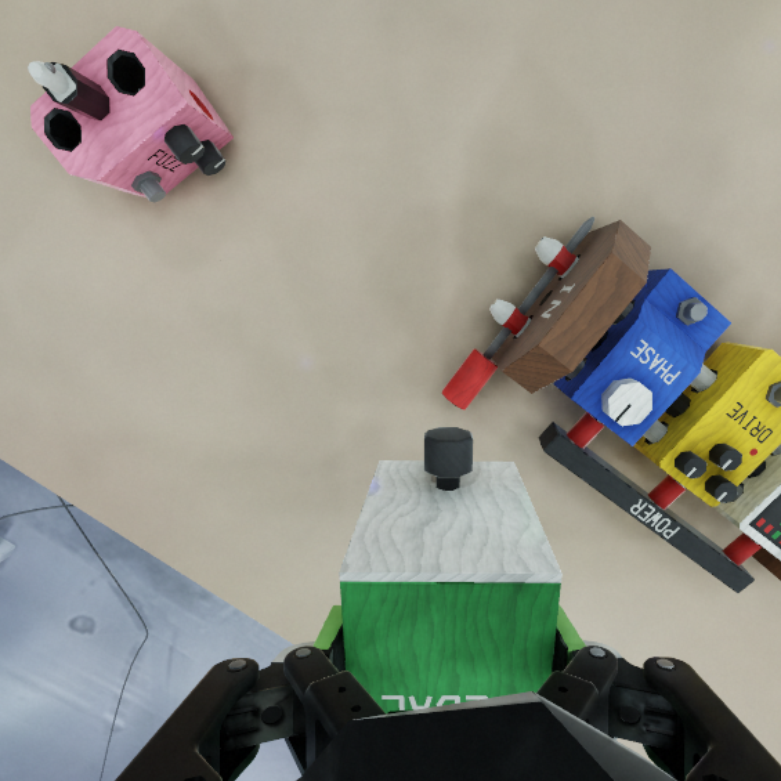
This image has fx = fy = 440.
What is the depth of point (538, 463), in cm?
34.8
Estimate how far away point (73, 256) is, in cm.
30.2
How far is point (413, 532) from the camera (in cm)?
16.9
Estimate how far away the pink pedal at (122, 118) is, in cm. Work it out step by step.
Real size ≈ 8.5 cm
Edges: (59, 162), (186, 74)
Apparent size = sqrt((186 - 59)^2 + (162 - 74)^2) = 155 px
Depth = focal length * real size / apparent size = 440 * 8.5 / 155 = 24.1 cm
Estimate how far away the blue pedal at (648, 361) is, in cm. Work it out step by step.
Real size ≈ 9.5 cm
Edges: (599, 419), (703, 298)
Apparent size = sqrt((703 - 599)^2 + (419 - 298)^2) = 160 px
Depth = focal length * real size / apparent size = 440 * 9.5 / 160 = 26.1 cm
